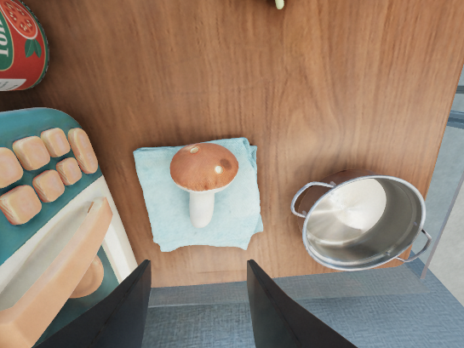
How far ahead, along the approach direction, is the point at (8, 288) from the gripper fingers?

Around 0.7 in.

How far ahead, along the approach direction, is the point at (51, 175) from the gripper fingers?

Around 1.6 in.

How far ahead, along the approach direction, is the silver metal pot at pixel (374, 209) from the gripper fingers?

Around 4.5 in.

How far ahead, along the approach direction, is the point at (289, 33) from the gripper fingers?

Around 2.7 in.

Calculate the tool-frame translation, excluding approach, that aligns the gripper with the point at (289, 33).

2.5 in to the right, 5.6 in up.

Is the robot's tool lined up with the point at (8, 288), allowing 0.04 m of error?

Nope.

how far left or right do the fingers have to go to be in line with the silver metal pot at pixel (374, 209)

6.6 in to the right.

